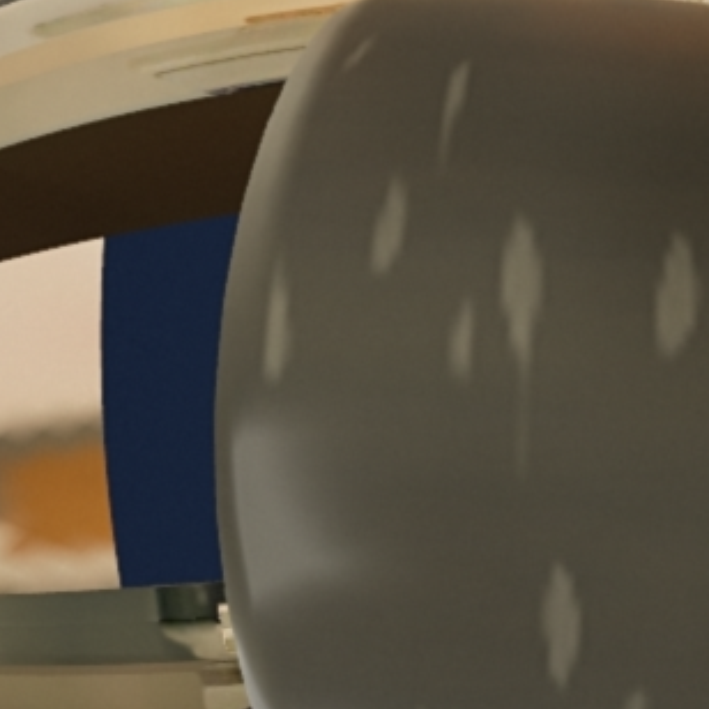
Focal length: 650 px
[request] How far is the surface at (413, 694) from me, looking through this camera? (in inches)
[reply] 1.8
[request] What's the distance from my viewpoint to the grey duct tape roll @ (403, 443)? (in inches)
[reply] 1.8
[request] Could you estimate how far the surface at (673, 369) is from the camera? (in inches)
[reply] 1.6
